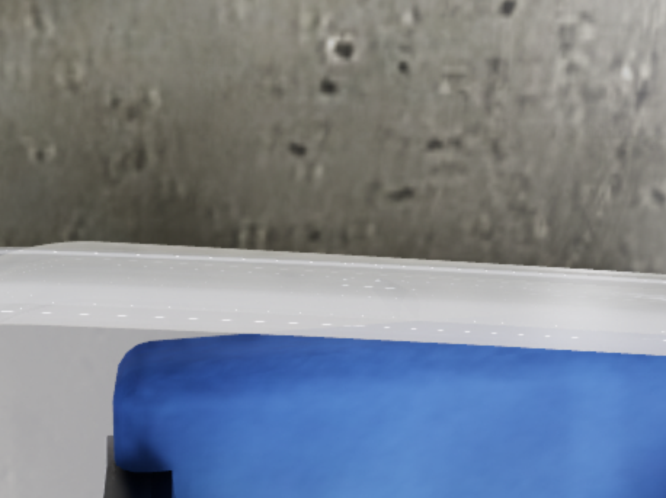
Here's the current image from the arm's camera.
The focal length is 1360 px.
Say the depth of the surface at <199, 421>.
A. 145 mm B. 77 mm C. 41 mm D. 272 mm
A.
Camera-to-surface at <339, 47> range?
A. 246 mm B. 83 mm C. 171 mm D. 119 mm
C.
Depth of the surface at <76, 127> from the viewer?
A. 170 mm B. 305 mm
A.
Checking: how far is the surface at <149, 189> from the surface at <467, 141>?
A. 72 mm B. 41 mm C. 127 mm
B.
please estimate depth for the surface at <355, 132>
A. 174 mm B. 360 mm
A.
Find the depth of the surface at <467, 141>.
A. 1552 mm B. 175 mm C. 750 mm D. 363 mm
B.
